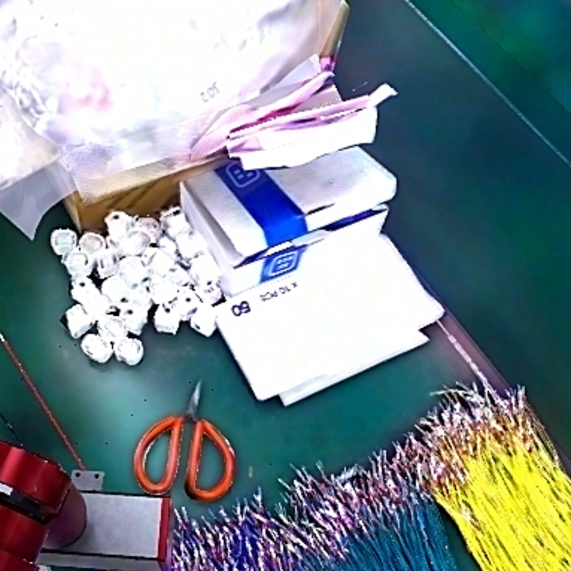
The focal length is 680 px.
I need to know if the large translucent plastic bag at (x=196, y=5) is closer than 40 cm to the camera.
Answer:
no
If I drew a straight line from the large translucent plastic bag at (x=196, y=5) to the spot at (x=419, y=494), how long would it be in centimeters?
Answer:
approximately 48.3 cm
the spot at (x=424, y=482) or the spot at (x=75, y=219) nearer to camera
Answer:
the spot at (x=424, y=482)
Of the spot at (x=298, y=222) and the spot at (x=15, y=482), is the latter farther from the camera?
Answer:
no
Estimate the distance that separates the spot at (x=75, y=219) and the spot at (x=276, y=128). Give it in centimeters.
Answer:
approximately 28.8 cm
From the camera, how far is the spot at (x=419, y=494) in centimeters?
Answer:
approximately 63.6 cm
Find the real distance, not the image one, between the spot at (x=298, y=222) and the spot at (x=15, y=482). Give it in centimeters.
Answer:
approximately 42.0 cm
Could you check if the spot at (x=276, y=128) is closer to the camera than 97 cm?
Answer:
yes
